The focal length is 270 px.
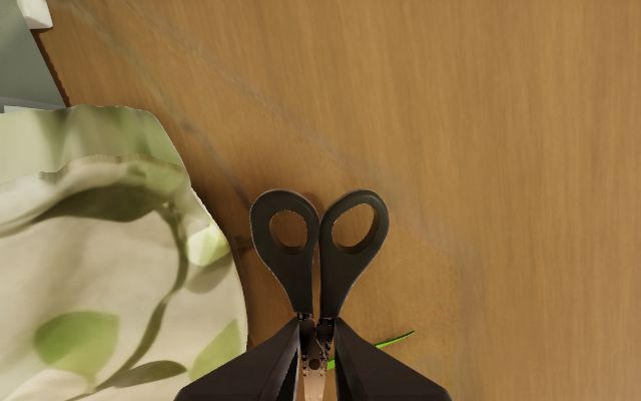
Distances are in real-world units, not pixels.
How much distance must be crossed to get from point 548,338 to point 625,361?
63mm

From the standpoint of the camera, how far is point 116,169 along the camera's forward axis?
10.8cm

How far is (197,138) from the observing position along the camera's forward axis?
0.16m

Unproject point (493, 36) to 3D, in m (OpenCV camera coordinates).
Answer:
(0.097, -0.092, 0.154)

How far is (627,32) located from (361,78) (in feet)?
0.50

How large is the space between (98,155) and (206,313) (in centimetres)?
10.3

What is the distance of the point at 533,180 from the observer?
0.17 metres

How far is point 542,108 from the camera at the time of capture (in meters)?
0.16

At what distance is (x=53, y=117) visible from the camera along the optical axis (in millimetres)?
113

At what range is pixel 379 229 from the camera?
113 mm

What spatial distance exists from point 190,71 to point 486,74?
0.558 ft

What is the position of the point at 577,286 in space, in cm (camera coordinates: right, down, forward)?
(17.5, 5.8, 18.6)

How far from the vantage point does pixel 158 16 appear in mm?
151

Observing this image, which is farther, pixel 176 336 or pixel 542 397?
pixel 542 397

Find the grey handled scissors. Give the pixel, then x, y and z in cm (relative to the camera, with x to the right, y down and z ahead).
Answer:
(285,270), at (-1.5, 2.9, 11.6)

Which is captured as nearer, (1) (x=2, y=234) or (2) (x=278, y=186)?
(1) (x=2, y=234)

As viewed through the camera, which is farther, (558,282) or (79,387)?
(558,282)

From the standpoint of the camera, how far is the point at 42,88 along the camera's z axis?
13.4cm
